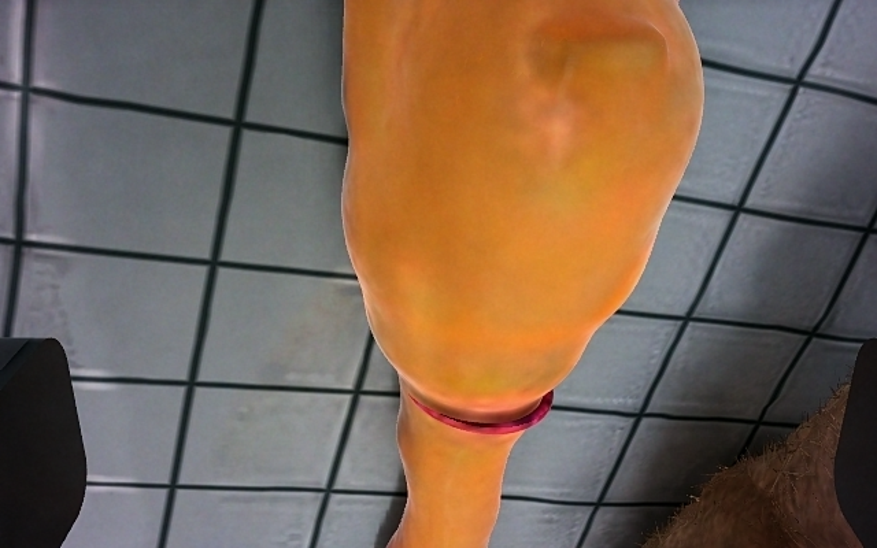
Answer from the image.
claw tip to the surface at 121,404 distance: 0.161 metres.
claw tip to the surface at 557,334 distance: 0.092 metres.
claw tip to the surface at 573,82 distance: 0.067 metres.
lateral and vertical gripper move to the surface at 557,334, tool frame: Right: 0.023 metres; down: 0.036 metres.
